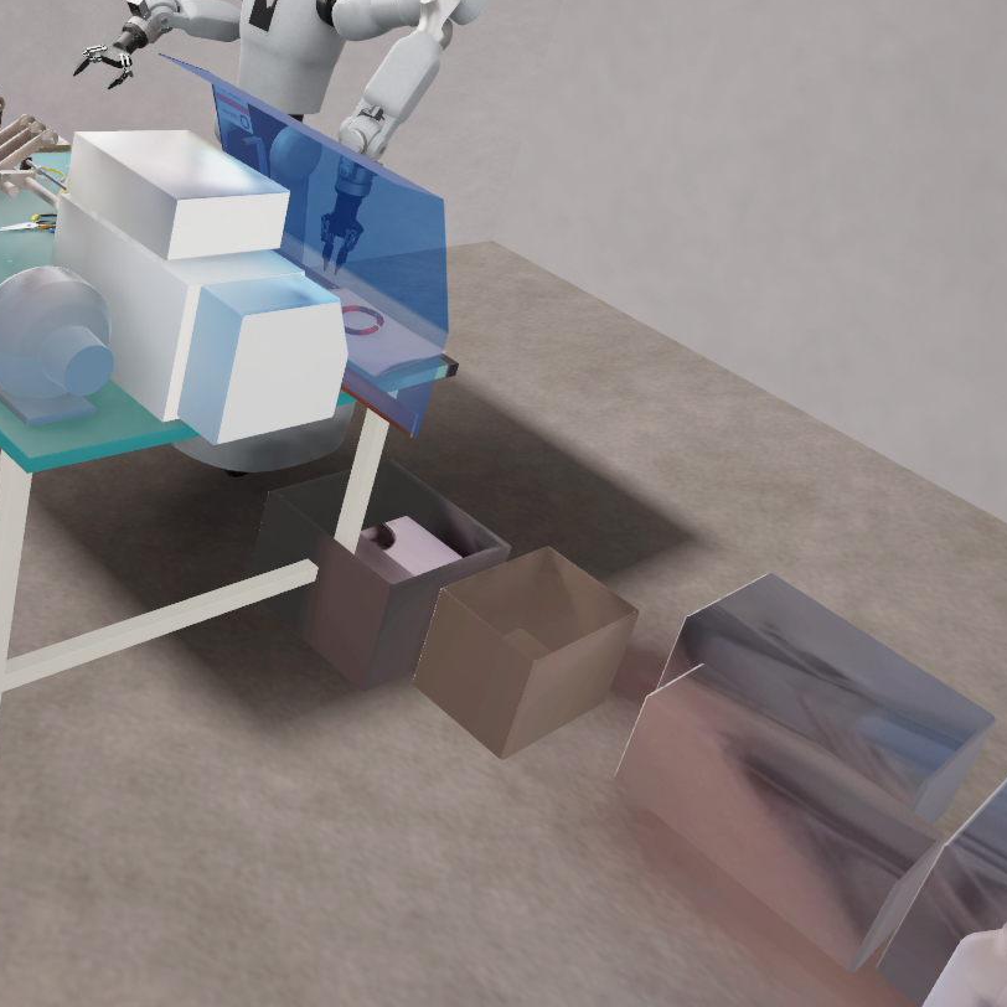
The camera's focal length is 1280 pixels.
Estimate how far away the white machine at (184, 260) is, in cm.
229.4
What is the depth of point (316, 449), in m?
3.484
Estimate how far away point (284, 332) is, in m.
2.101
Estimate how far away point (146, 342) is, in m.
2.156
